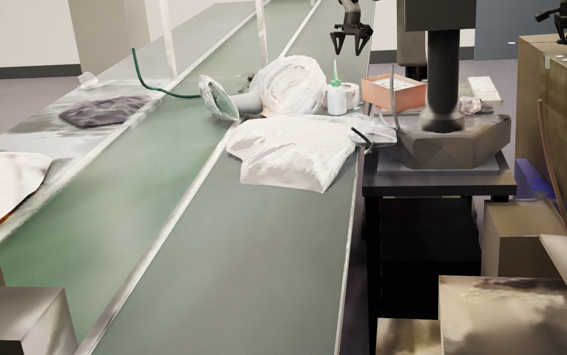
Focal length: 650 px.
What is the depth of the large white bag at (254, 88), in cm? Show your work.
True span: about 41.6 cm
Edges: (199, 92), (326, 83)
Span in the image = sqrt((326 - 199)^2 + (92 - 83)^2) = 127 px
Distance from the camera = focal length * true span / span in the image = 650 * 41.6 / 127 = 212.9 cm
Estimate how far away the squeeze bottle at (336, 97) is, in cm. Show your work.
True span: about 9.4 cm
Edges: (336, 86), (337, 114)
Span in the image = sqrt((337 - 336)^2 + (114 - 86)^2) = 28 px
Distance from the camera = focal length * true span / span in the image = 650 * 9.4 / 28 = 218.2 cm
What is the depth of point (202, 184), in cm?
169.3
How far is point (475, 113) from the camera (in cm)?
198.7
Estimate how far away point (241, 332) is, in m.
1.09
